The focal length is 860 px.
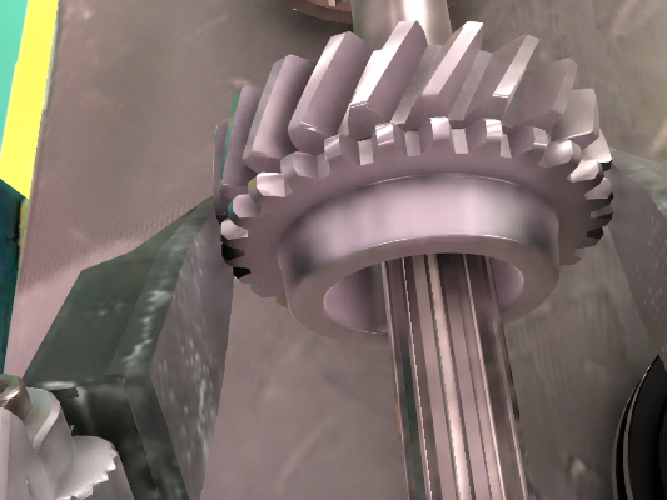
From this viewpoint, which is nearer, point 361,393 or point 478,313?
point 478,313

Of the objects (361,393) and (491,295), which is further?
(361,393)

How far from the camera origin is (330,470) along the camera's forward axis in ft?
0.565

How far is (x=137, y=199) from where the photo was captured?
0.674 ft

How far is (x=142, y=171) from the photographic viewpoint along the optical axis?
8.21 inches

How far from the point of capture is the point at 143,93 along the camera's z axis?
0.219m

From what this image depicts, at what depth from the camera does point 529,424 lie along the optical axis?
6.74 inches

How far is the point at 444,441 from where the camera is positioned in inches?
4.14

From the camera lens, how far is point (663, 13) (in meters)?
0.210

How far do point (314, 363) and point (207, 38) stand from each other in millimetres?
94

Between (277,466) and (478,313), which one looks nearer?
(478,313)

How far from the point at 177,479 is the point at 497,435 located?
0.130 feet

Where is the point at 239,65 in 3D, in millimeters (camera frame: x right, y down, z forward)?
(-24, -47, 219)

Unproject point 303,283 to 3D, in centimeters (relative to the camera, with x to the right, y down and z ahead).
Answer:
(-0.4, 0.4, 11.6)

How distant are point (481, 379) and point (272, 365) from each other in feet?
0.264

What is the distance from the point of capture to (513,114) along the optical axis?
0.113 metres
